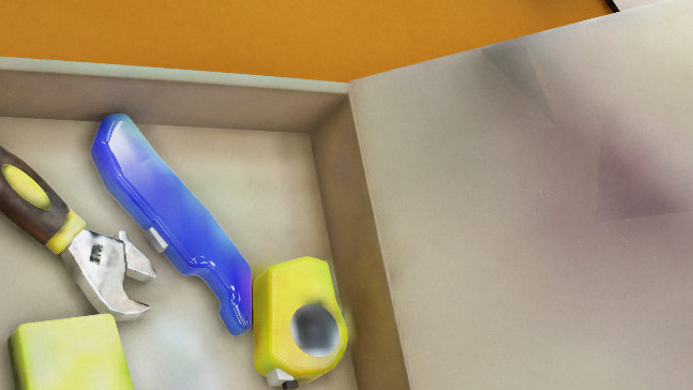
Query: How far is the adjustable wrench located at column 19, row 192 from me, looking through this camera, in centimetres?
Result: ~66.2 centimetres
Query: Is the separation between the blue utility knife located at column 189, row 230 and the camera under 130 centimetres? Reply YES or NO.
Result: YES
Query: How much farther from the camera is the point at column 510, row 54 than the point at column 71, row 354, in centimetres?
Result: ~11.7 centimetres
